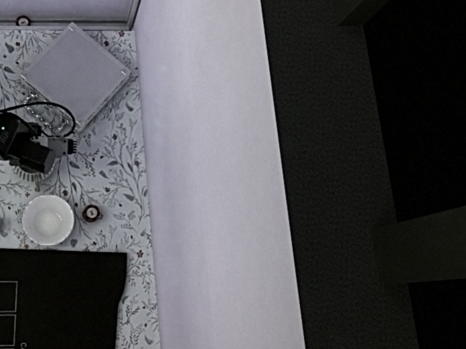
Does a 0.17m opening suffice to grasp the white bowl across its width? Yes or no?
Yes
